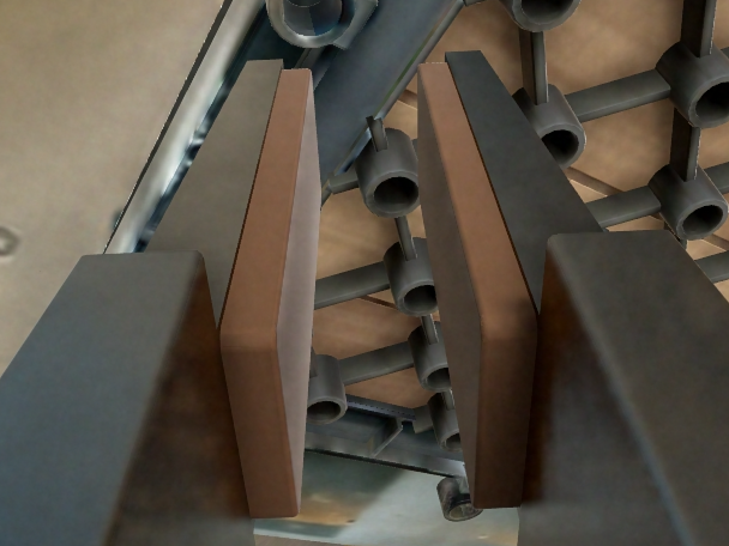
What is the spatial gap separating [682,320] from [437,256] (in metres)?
0.036

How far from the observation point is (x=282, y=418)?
4.4 cm

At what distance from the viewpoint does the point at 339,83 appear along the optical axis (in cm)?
12.9

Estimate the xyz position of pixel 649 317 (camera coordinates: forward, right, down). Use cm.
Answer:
(3.1, 1.2, 0.2)

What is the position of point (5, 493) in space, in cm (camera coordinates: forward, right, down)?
(2.5, -1.2, 0.7)

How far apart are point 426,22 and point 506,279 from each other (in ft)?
0.292

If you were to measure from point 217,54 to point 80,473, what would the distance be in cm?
12.7

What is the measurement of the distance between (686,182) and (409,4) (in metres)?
0.070

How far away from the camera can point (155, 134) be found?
14.7cm

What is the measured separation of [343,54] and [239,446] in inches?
3.63

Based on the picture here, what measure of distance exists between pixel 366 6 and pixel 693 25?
59 millimetres

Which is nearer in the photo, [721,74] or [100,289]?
[100,289]

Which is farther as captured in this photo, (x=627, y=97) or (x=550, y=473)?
(x=627, y=97)

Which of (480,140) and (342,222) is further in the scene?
(342,222)

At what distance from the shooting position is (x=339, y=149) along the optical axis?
13.8 centimetres

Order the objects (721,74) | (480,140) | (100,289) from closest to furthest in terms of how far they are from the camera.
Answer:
(100,289) < (480,140) < (721,74)

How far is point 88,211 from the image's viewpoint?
157 mm

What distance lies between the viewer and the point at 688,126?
14.4cm

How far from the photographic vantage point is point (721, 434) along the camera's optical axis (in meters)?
0.026

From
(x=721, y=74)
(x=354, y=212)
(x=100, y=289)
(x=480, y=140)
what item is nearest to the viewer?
(x=100, y=289)

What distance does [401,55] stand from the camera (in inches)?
4.99

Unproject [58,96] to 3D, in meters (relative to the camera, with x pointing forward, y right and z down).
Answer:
(0.138, -0.055, -0.032)

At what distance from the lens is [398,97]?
0.131 meters
